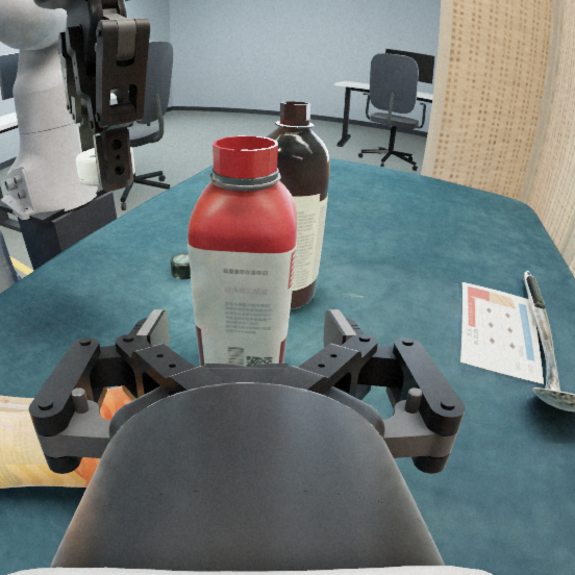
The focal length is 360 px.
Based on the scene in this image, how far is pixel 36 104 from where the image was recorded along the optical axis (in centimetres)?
40.3

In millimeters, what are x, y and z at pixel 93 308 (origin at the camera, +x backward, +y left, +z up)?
(-330, 196, -25)

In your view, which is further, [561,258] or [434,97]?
[434,97]

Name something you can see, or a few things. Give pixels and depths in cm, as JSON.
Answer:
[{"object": "red white juice bottle", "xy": [229, 213], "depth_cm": 17.5}, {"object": "white printed card", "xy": [498, 328], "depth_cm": 34.4}]

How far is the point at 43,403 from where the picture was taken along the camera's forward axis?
8.8 centimetres

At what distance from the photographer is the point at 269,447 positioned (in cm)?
5.3

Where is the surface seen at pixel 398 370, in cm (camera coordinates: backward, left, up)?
(-14.7, -4.8, -3.6)

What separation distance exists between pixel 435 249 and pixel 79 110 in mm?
454

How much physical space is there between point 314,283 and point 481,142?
2.548 feet

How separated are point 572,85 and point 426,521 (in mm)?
977

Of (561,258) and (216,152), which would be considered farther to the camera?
(561,258)

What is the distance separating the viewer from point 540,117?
0.82m

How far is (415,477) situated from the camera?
0.22 m

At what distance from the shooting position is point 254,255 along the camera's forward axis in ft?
0.60

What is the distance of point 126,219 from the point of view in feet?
1.63

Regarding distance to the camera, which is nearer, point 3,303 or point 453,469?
point 453,469

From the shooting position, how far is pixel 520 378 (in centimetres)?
28.8

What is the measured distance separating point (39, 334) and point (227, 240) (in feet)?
0.81
